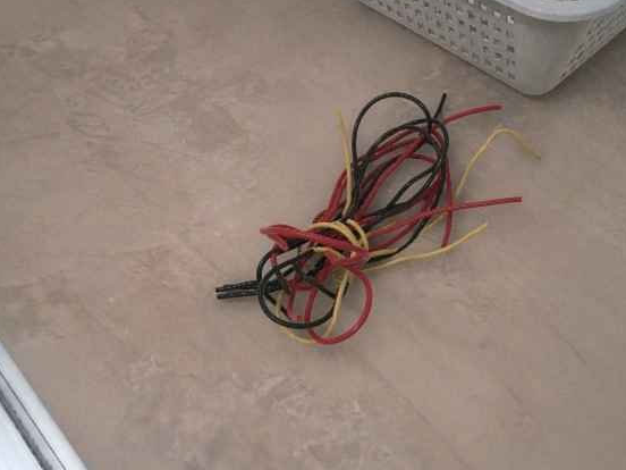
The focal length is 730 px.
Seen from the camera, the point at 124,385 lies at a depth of 417 millimetres.
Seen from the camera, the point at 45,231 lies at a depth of 491 millimetres.
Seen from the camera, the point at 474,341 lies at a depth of 413 millimetres.
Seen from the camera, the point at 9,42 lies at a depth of 619 millimetres.
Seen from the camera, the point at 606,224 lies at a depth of 451 millimetres.
